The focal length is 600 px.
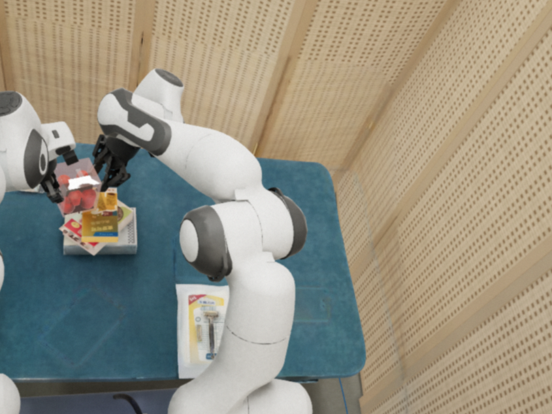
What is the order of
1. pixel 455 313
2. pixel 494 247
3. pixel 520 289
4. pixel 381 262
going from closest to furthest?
pixel 520 289 → pixel 494 247 → pixel 455 313 → pixel 381 262

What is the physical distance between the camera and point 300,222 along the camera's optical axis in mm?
988

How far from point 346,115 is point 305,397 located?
149.6cm

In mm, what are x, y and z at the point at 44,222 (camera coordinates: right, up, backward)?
(-612, -42, -1566)

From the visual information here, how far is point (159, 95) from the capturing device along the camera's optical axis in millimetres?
1250

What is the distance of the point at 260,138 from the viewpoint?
231.8 cm

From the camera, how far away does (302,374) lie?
1.506 metres

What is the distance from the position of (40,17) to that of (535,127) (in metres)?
1.638

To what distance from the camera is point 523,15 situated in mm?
1560

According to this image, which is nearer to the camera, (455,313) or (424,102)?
(455,313)

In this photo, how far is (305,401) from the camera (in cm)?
105.2

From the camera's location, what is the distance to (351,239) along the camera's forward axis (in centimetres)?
252.8

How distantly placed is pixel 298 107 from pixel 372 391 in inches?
42.57

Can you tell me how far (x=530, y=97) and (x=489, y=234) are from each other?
0.368 meters

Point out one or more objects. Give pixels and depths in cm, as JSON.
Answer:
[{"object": "razor blister pack", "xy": [210, 317], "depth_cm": 150.7}]

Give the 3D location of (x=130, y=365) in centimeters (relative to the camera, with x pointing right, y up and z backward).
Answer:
(-34.4, -37.5, -140.6)

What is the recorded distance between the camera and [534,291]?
1429mm

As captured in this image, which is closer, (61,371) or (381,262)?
(61,371)
